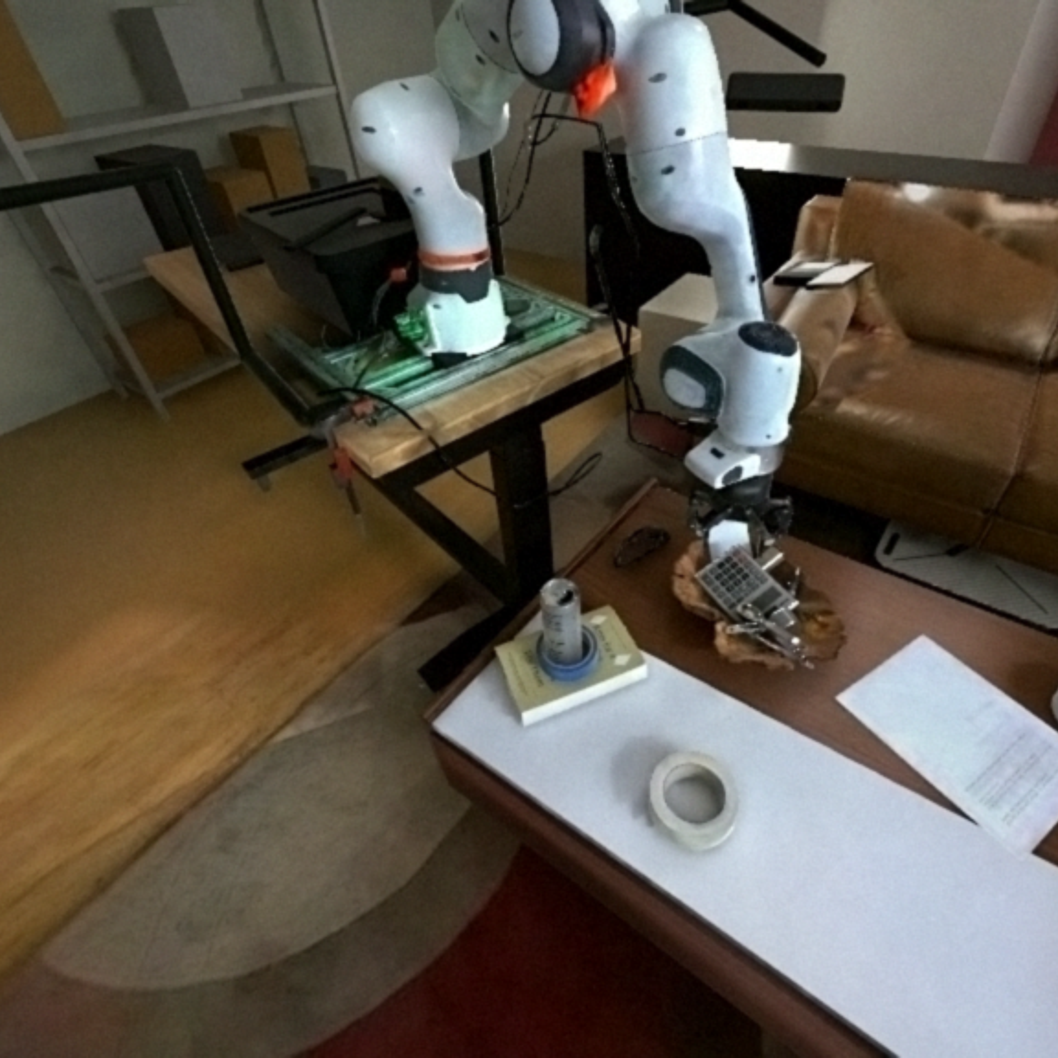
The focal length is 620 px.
Exceeds 20 cm in width: the whitish tape roll at pixel (704, 770)? Reply YES or NO.
NO

Let me know the depth of the calculator at pixel (746, 585). Reply in plain English.
I'd say 105.2 cm.

Of the olive-green book at pixel (533, 704) and the white board at pixel (908, 959), which lies nearer to the camera? Reply in plain English.
That's the white board.

